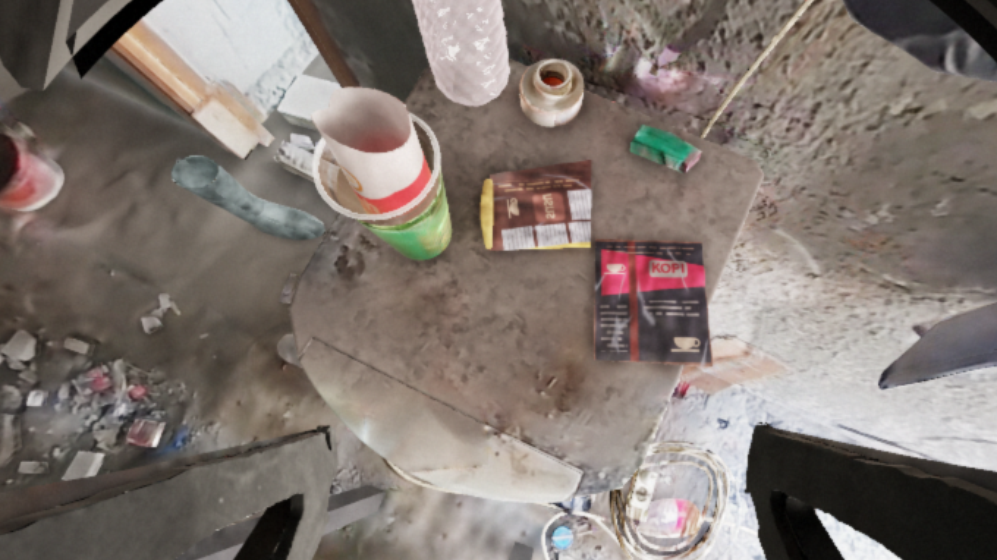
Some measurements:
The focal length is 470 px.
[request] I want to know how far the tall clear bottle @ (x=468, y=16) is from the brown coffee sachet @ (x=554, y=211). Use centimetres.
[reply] 14.6 centimetres
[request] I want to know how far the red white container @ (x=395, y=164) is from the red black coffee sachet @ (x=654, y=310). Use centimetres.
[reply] 21.2 centimetres
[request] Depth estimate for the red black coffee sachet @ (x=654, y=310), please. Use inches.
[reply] 14.0 inches
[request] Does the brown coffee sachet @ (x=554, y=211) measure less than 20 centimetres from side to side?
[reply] Yes
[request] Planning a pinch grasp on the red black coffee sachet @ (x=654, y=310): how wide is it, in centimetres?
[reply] 8.6 centimetres
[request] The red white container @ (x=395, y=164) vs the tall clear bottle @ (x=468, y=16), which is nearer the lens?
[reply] The red white container
